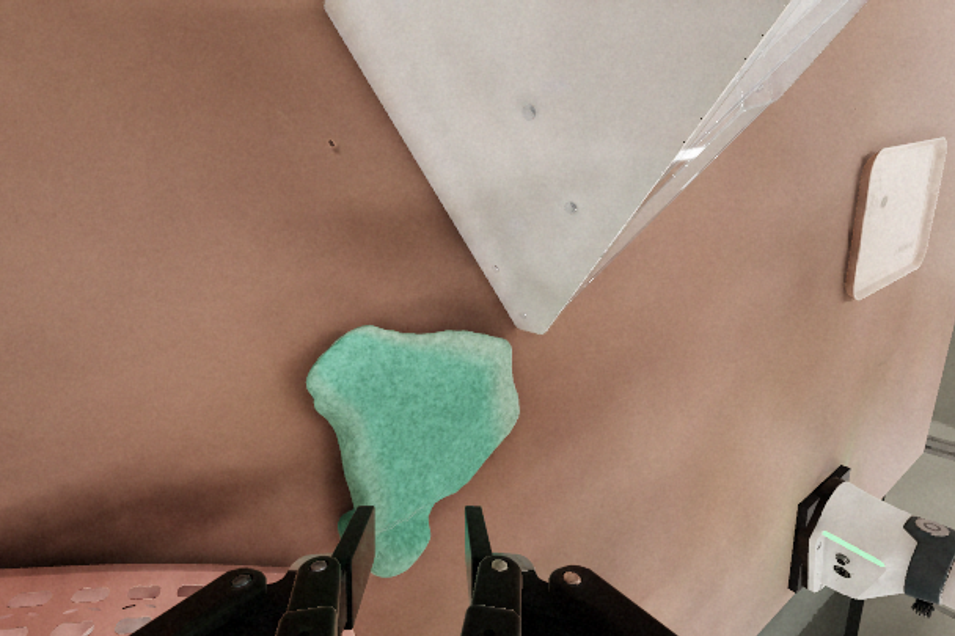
Compute the left/right, up/down and forward/back components of the move to the green cloth at (395, 435), in the hand frame.
(A) right: 0.022 m, up: 0.013 m and forward: 0.093 m
(B) left: 0.022 m, up: 0.013 m and forward: 0.093 m

(B)

What vertical correction in the tool frame aligns the tool tip with the spot at pixel (547, 280)?
(A) down: 0.110 m
(B) up: 0.110 m

(B)

Where's the spot at pixel (401, 129) relative to you, gripper frame, all three ways?
(A) left: 0.017 m, down: 0.204 m and forward: 0.082 m
(B) left: 0.017 m, up: 0.204 m and forward: 0.082 m

(B)

How far should you strafe to line up with the spot at pixel (547, 280)?
(A) left: 0.071 m
(B) right: 0.071 m

(B)

